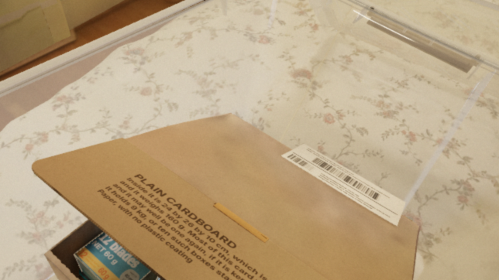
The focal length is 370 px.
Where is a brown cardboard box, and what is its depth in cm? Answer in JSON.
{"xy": [269, 276], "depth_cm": 25.4}
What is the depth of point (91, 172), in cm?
28.5
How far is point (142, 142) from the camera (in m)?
0.358
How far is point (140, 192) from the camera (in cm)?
28.4
